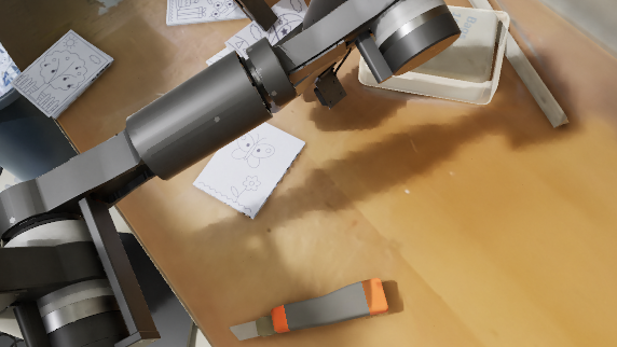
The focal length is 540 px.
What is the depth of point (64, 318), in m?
0.40
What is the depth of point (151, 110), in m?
0.42
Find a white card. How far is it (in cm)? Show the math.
Position in the image: (233, 179)
Endpoints: (223, 200), (273, 127)
Size in pixels = √((273 − 223)² + (200 − 127)²) = 88 px
Real size ≈ 11.8 cm
Distance from the camera = focal length × real size / size in pixels = 540 × 11.8 / 88 = 72.4 cm
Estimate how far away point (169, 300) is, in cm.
146.8
